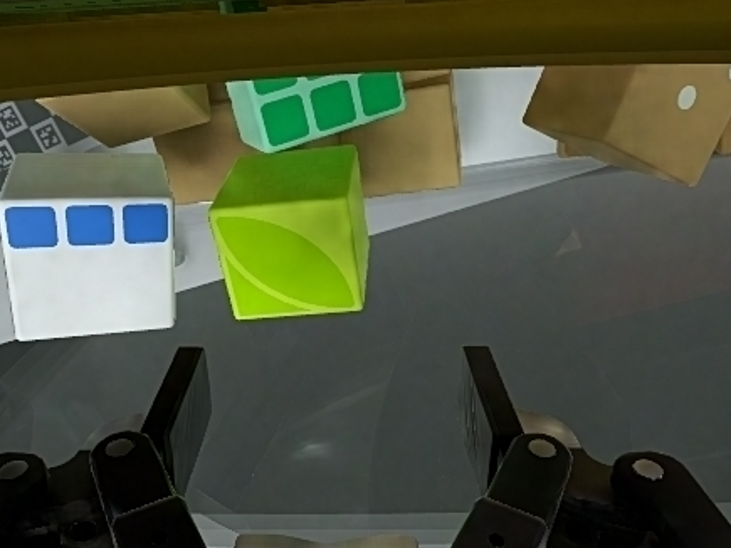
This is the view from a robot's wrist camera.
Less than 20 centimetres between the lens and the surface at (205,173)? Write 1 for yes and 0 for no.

0

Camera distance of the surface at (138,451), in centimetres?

12.1 centimetres

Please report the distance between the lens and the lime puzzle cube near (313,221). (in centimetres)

24.3 centimetres

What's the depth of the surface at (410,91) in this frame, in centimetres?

31.6 centimetres

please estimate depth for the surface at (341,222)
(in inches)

9.6 inches

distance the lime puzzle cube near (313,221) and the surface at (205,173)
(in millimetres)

132 millimetres

